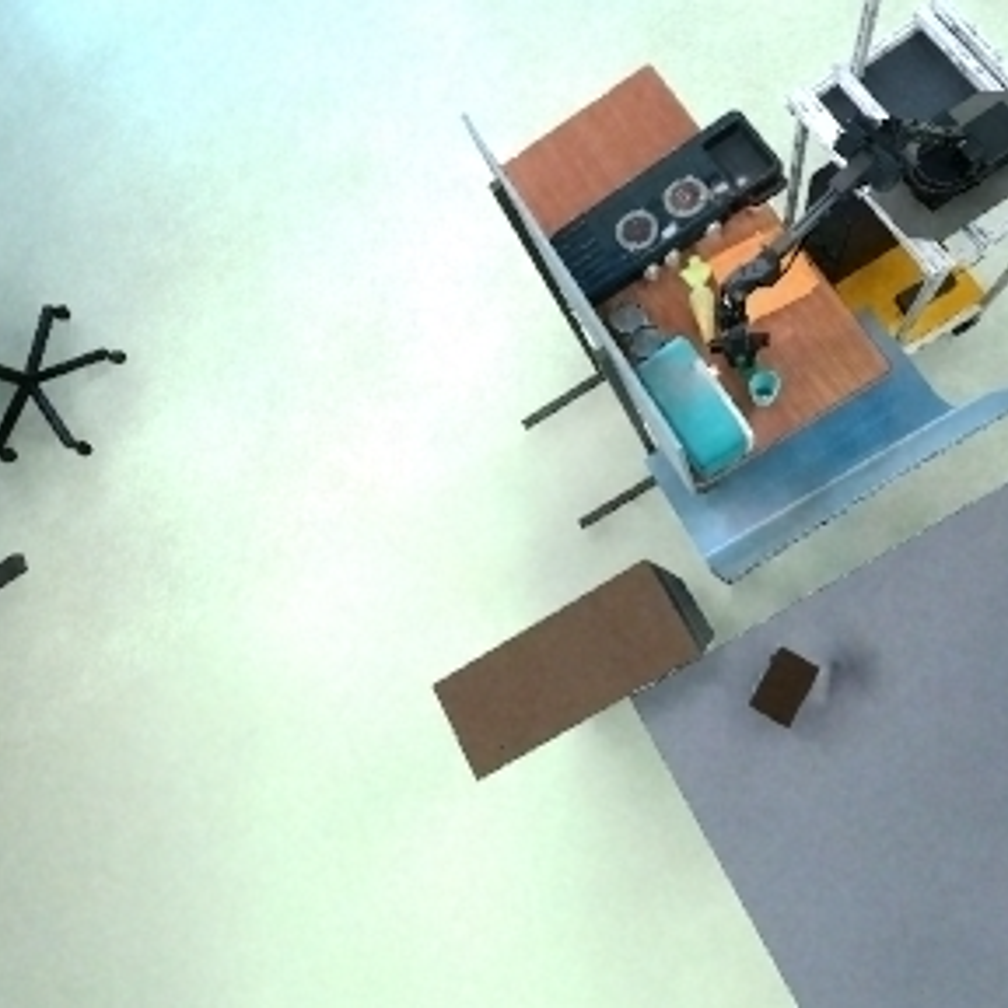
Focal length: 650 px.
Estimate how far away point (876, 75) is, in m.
1.306
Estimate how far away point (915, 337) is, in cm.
168.3
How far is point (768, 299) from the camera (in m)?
1.251
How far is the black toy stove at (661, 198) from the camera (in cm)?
132.9
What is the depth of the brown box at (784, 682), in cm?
103.6
